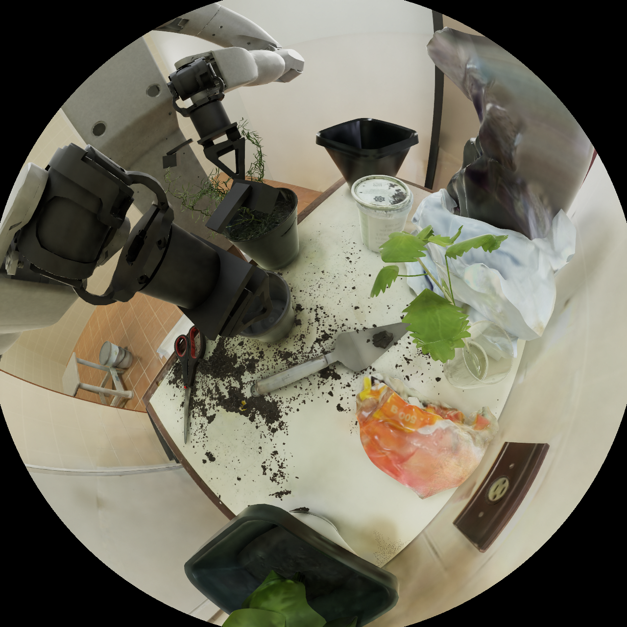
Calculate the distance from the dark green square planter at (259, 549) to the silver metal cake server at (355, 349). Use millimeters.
~301 mm
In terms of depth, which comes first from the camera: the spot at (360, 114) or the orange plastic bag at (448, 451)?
the orange plastic bag at (448, 451)
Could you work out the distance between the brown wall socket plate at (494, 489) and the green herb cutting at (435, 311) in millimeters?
~211 mm
